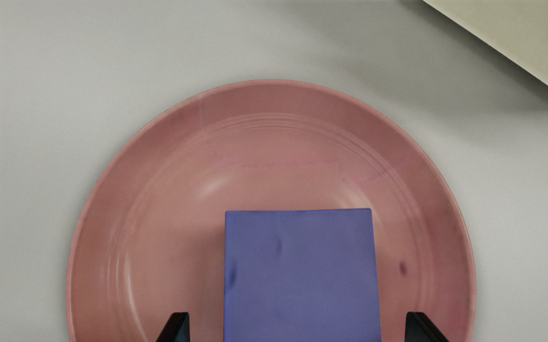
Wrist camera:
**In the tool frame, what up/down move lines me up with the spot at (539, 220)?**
up 1.2 inches

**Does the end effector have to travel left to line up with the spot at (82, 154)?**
yes

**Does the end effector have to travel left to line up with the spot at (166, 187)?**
yes

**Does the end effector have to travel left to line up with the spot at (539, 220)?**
no

